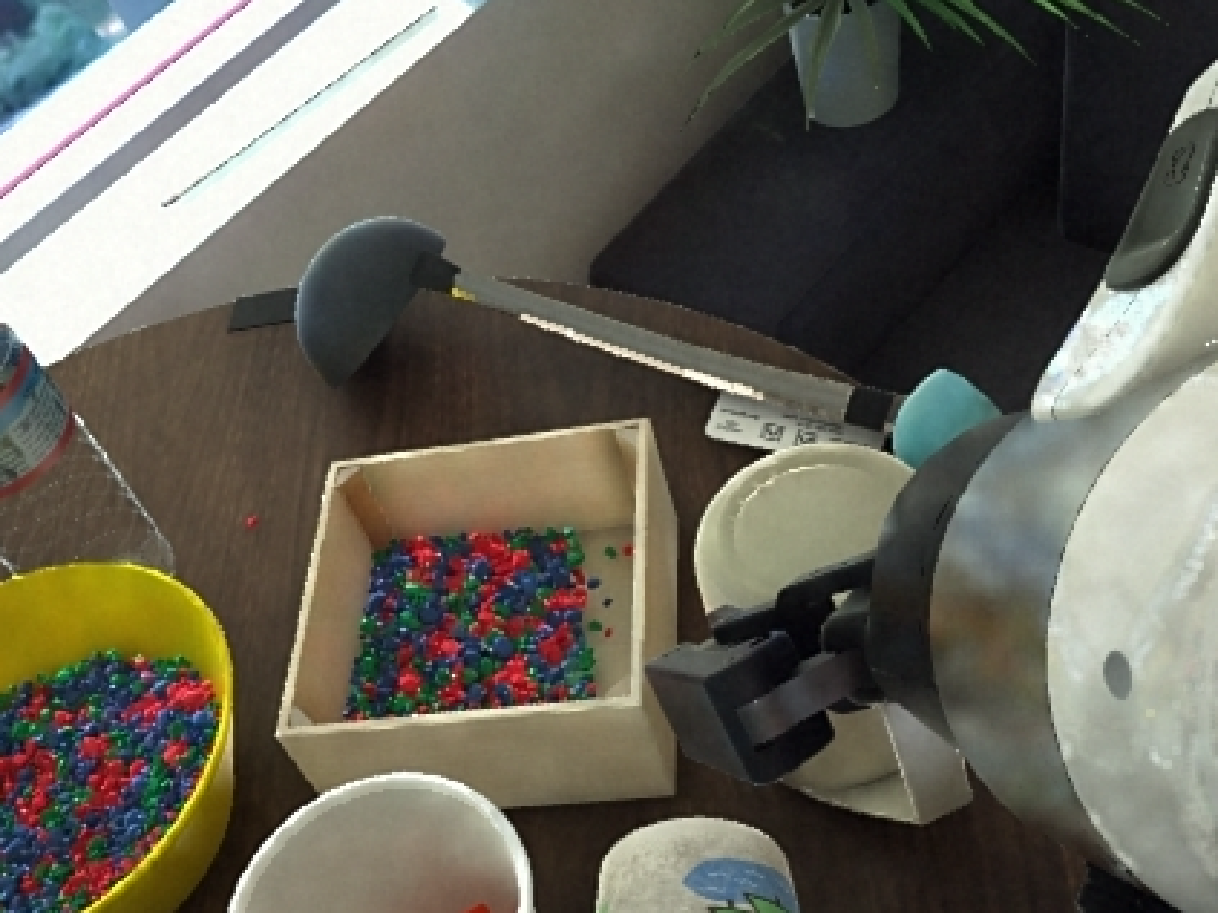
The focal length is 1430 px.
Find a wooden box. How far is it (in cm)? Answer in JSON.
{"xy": [542, 479], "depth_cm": 57.6}
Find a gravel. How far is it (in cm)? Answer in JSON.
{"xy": [427, 692], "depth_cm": 55.8}
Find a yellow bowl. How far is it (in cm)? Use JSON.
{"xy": [35, 779], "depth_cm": 58.2}
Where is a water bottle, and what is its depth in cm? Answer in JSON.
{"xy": [24, 459], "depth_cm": 55.8}
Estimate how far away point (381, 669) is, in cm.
57.0
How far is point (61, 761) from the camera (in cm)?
57.9
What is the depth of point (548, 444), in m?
0.56
